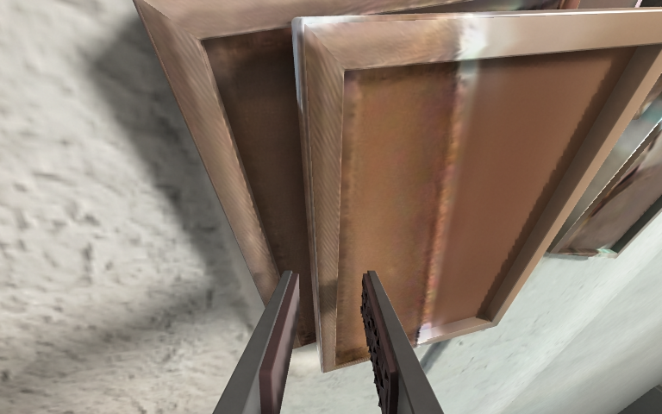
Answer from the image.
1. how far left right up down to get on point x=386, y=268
right by 28 mm and up by 4 mm
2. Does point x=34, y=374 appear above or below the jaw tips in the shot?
below
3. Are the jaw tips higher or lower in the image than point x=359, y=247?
lower
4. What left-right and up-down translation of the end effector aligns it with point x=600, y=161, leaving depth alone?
right by 117 mm and up by 57 mm
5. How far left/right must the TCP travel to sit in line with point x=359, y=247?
right by 13 mm
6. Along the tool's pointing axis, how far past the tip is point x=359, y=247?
about 6 mm
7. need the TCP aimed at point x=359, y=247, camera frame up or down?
up
